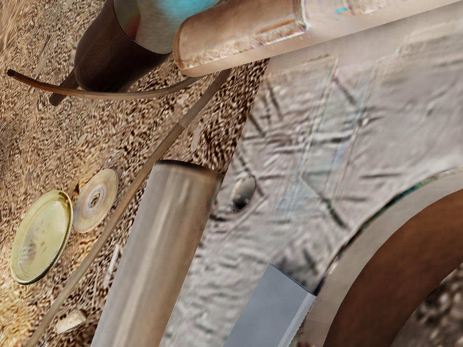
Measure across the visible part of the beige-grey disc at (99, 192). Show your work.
Actual size ≈ 5.9 cm
Endpoints: (79, 232), (111, 169)
Size in pixels = √((111 - 79)² + (232 - 169)²) = 71 px
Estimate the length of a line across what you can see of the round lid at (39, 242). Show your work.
Actual size ≈ 8.8 cm
Endpoints: (20, 284), (63, 191)
Size in pixels = √((63 - 20)² + (284 - 191)²) = 102 px
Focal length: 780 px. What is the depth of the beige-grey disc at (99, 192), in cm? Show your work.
Depth = focal length × actual size / size in pixels = 780 × 5.9 / 71 = 64.8 cm
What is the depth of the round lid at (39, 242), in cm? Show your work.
Depth = focal length × actual size / size in pixels = 780 × 8.8 / 102 = 67.3 cm
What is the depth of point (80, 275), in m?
0.520
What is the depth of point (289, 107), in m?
0.316
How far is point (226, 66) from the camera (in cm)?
36.0
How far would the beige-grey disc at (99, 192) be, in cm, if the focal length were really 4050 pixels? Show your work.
Depth = focal length × actual size / size in pixels = 4050 × 5.9 / 71 = 336.5 cm
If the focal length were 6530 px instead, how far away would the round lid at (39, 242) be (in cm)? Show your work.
Depth = focal length × actual size / size in pixels = 6530 × 8.8 / 102 = 563.4 cm
